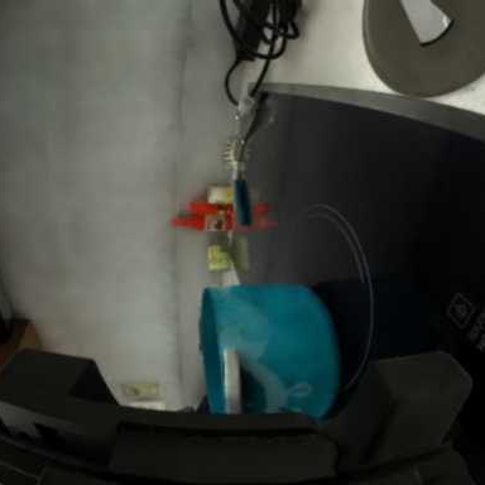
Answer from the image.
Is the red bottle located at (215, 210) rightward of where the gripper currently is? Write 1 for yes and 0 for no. 0
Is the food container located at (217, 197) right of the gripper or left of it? left
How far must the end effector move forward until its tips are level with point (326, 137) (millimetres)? approximately 102 millimetres
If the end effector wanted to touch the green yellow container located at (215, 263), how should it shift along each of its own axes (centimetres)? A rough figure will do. 4 centimetres left, 7 centimetres down and 40 centimetres forward
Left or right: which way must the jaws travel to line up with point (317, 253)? right
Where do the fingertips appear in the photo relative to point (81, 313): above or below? below
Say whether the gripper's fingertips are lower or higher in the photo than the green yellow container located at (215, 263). lower
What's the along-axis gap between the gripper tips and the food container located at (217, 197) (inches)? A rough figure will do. approximately 16 inches
